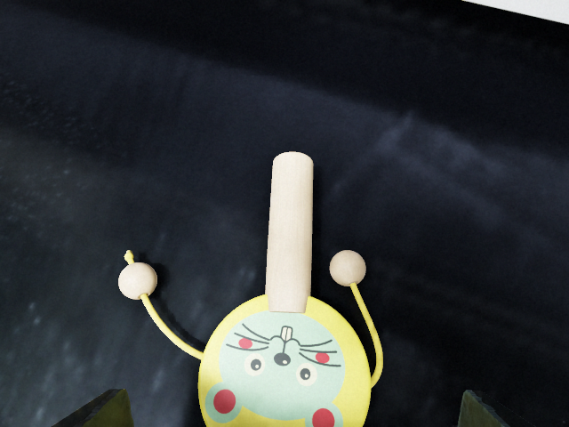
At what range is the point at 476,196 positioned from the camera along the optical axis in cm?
15.1

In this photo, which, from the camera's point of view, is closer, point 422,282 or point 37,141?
point 422,282

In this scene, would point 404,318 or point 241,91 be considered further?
point 241,91

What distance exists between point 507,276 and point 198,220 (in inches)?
4.43

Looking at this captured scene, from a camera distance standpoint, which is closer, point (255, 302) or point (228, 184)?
point (255, 302)

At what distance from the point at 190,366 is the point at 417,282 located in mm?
81

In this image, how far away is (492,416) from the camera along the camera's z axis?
0.075 metres

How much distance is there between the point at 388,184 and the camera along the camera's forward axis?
0.508 ft

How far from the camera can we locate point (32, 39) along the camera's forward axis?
199mm

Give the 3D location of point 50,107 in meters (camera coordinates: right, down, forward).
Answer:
(-0.106, -0.048, 0.177)

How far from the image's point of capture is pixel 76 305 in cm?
13.5

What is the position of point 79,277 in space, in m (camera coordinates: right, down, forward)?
(-0.073, 0.023, 0.140)

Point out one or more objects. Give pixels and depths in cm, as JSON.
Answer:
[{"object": "yellow rattle drum", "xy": [303, 380], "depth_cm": 11.3}]

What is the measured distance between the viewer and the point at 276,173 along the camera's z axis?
0.458ft

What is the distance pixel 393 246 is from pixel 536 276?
0.162 feet

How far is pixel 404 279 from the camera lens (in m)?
0.137

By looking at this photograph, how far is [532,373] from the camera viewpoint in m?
0.122

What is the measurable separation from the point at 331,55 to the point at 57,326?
0.528 ft
